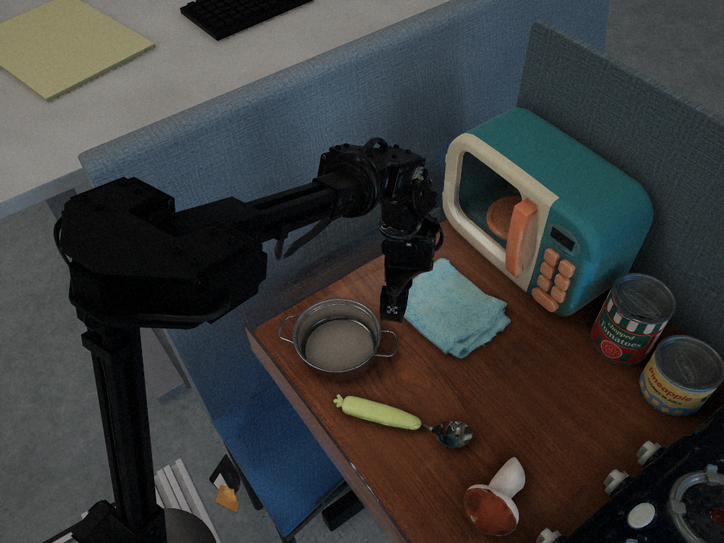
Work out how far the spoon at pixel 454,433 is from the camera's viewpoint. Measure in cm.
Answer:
65.6
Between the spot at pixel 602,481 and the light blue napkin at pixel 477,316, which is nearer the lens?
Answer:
spot at pixel 602,481
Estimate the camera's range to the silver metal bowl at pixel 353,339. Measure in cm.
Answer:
73.7
